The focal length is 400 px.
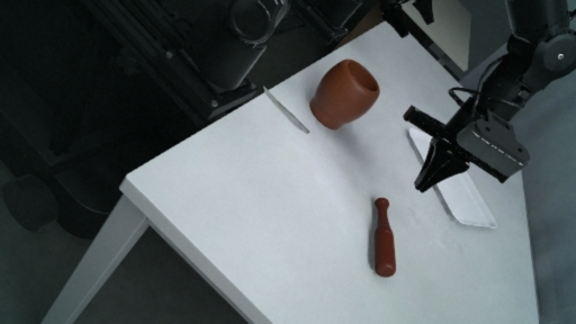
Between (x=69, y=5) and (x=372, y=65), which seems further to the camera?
(x=372, y=65)

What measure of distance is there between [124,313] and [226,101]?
776 mm

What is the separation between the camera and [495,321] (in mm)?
696

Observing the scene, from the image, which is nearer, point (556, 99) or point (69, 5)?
point (69, 5)

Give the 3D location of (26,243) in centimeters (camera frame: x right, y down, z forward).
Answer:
(-67.5, 21.0, 101.9)

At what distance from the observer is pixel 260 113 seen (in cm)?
64.1

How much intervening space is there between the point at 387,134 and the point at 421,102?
0.336 m

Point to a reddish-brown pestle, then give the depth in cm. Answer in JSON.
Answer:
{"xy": [386, 253], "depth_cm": 57.1}

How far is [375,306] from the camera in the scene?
0.535 m

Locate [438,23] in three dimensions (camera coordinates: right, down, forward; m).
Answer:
(0.804, -0.744, 2.116)

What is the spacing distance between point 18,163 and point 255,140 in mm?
771

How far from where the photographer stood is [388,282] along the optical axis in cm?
58.2

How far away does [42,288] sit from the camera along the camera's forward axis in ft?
3.222

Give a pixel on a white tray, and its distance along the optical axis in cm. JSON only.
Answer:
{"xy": [468, 197], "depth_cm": 93.7}

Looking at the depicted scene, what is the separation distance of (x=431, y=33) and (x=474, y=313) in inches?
59.87

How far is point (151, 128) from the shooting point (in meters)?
1.206

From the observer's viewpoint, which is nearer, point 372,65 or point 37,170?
point 37,170

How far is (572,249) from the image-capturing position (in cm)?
106.6

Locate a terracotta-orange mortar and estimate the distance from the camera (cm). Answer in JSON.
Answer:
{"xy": [358, 92], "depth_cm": 67.4}

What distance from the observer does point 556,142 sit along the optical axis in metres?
1.459
